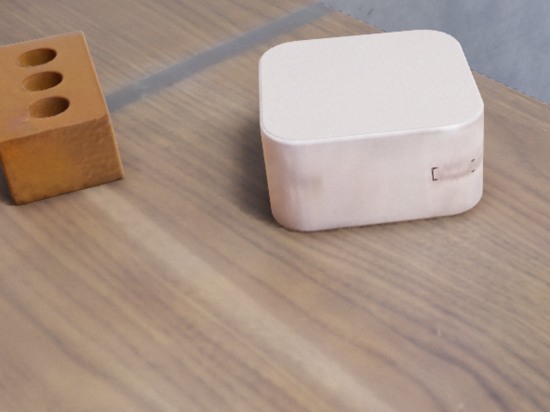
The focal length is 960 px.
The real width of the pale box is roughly 4.0in.
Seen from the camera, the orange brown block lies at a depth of 18.9in.
